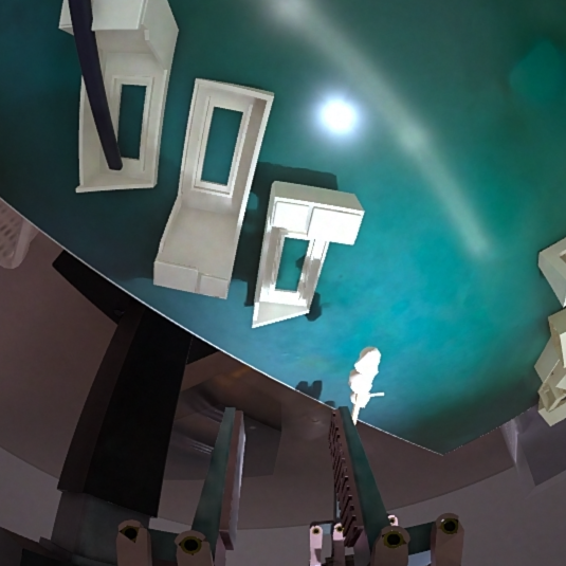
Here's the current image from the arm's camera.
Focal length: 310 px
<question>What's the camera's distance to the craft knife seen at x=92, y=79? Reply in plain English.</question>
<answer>The craft knife seen at x=92, y=79 appears at a camera distance of 4.3 inches.</answer>
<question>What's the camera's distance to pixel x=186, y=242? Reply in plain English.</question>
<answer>Pixel x=186, y=242 appears at a camera distance of 7.3 inches.</answer>
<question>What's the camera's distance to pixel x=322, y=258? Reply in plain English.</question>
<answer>Pixel x=322, y=258 appears at a camera distance of 8.9 inches.</answer>
